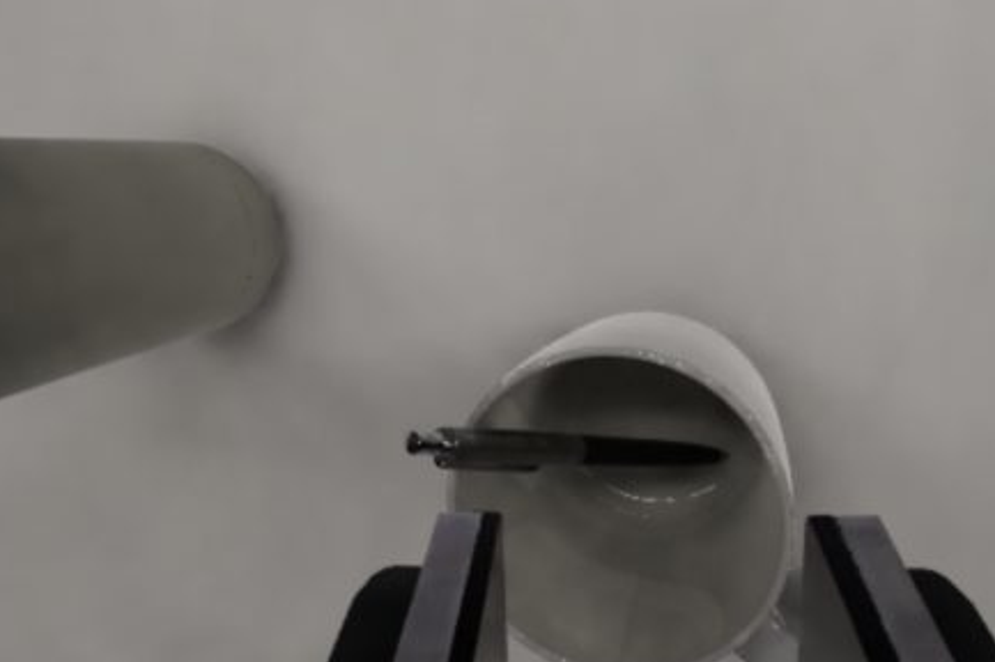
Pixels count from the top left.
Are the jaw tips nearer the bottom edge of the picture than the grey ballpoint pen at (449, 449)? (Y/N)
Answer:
Y
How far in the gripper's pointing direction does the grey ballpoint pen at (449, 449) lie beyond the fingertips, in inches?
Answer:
4.7
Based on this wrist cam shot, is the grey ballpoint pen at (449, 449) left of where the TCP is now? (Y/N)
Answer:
Y
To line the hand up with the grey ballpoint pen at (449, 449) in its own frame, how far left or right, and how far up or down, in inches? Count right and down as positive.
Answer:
[-1.7, 1.9]
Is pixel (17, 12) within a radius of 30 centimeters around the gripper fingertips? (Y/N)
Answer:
N
